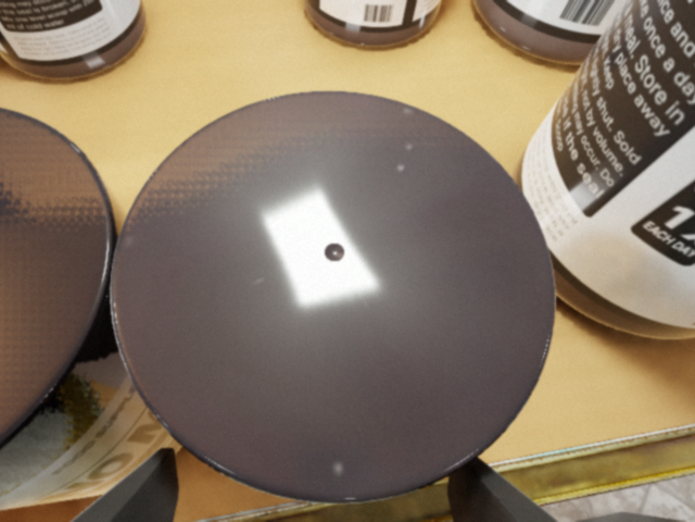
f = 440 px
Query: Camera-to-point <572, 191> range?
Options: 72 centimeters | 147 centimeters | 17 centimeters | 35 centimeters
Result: 17 centimeters
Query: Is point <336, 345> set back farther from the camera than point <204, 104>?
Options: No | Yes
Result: No
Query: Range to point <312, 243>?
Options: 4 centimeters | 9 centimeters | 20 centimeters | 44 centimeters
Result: 9 centimeters
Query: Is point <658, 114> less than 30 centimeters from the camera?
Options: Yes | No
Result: Yes
